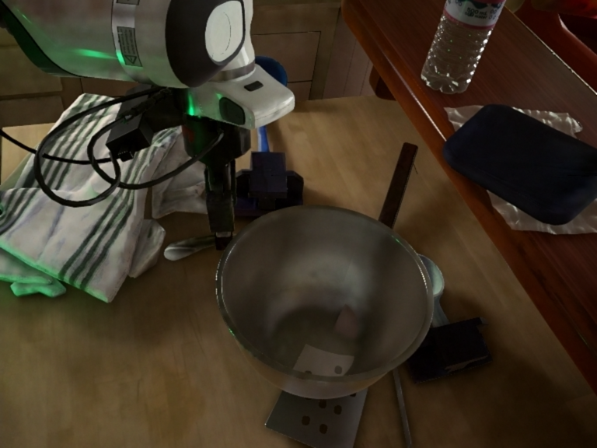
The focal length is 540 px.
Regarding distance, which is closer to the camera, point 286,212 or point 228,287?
point 228,287

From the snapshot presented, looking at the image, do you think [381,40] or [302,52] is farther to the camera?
[302,52]

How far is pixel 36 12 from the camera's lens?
41.6 cm

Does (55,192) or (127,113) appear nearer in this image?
(127,113)

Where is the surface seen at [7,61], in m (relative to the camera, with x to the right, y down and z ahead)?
(-0.607, -0.338, 1.126)

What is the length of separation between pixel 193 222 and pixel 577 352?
1.530 feet

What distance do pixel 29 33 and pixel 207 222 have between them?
1.104 ft

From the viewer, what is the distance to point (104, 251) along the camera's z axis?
608 mm

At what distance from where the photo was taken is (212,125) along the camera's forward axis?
563 mm

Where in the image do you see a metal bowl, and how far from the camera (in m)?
(296, 274), 0.650 m

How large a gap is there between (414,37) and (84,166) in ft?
1.63

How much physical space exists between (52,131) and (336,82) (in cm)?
102.1

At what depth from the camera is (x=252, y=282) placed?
616 millimetres

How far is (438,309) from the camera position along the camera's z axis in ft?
2.09

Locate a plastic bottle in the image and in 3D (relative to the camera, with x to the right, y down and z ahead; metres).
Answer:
(455, 29), at (0.185, -0.230, 0.638)

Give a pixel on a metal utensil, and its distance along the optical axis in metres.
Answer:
[190,243], 0.680 metres

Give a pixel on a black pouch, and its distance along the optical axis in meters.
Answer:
(553, 192), 0.573 meters

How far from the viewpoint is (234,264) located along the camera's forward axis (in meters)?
0.57

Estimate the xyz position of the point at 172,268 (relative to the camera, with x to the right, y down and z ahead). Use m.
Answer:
(-0.154, 0.055, 0.663)

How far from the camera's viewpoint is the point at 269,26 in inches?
50.08

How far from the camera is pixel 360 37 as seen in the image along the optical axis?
827 millimetres
